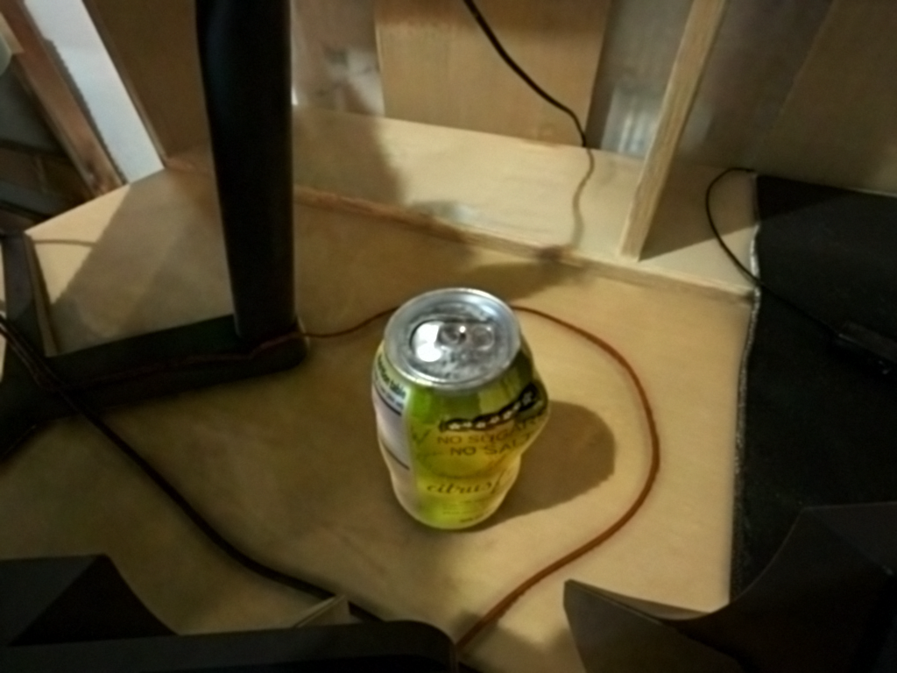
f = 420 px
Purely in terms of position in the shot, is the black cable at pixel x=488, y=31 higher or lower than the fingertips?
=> Higher.
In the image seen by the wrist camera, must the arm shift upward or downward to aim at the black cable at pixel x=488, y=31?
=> up
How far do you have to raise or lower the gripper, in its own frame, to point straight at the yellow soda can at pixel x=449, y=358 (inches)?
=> 2.8 up
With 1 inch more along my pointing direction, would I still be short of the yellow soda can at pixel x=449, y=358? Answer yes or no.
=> Yes.
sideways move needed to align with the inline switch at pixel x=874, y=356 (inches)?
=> 11.3 right
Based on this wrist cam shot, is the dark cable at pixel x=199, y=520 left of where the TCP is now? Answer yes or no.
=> Yes.
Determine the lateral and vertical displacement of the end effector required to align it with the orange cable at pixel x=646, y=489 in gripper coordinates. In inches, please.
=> 4.4 right, then 1.0 down
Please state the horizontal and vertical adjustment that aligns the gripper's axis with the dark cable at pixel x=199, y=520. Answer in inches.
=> 5.3 left, then 1.4 down
